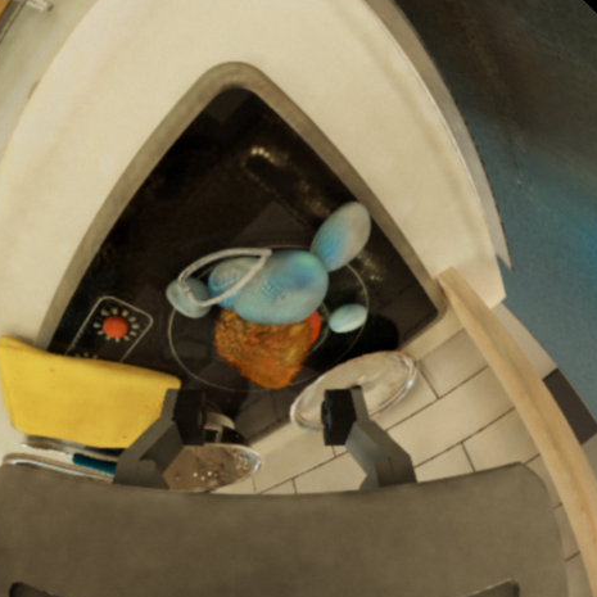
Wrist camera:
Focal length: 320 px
Query: Which way is the yellow folded cloth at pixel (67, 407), left or right of the gripper jaws?
Result: left
Query: How far away from the fingertips is the light blue plush toy?
Result: 4.5 centimeters
Query: Please say distance from gripper finger tip until the blue handled metal utensil.
Result: 20.1 centimeters
Query: How far across, left or right, is the spot at pixel (208, 476) from the jaws?
Result: left 4.5 centimeters
Query: How far are the pincers' tips from the spot at pixel (167, 71)?
Result: 12.6 centimeters
Query: how much left or right till im lined up with the spot at pixel (457, 449)
Result: right 13.5 centimeters
